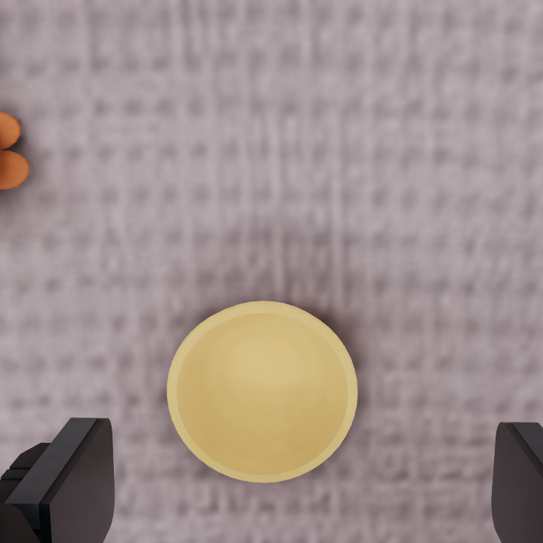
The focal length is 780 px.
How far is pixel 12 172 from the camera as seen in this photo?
0.667 feet

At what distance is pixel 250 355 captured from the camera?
0.708 feet

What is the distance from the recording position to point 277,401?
0.218 metres

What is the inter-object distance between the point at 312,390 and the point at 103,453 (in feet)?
0.278

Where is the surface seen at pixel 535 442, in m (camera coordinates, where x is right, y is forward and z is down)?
(0.046, 0.133, 0.030)

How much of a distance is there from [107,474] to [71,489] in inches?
0.92

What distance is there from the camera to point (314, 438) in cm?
21.0

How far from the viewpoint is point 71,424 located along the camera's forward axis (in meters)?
0.141

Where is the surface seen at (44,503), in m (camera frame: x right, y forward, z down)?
(-0.033, 0.112, 0.033)

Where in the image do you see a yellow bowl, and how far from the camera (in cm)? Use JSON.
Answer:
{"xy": [278, 416], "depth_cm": 21.8}

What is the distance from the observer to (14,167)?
0.203m

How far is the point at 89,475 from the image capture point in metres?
0.133

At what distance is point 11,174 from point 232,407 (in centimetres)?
8.6

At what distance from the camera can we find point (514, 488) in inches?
5.28
